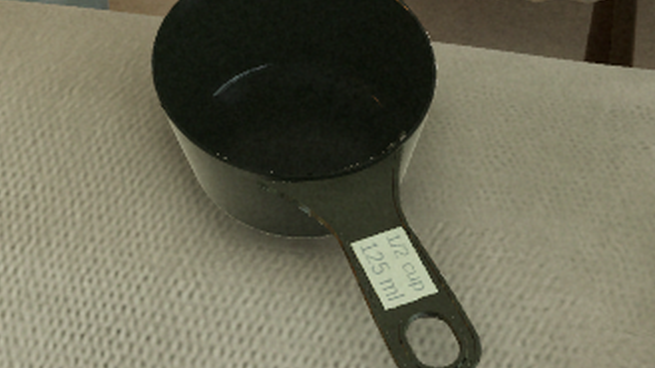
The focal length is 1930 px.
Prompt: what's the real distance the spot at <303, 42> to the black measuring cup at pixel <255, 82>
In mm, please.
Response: 20 mm

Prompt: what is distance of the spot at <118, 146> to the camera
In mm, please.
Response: 597 mm

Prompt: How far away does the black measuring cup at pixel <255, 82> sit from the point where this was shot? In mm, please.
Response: 611 mm

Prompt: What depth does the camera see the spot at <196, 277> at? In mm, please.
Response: 564 mm

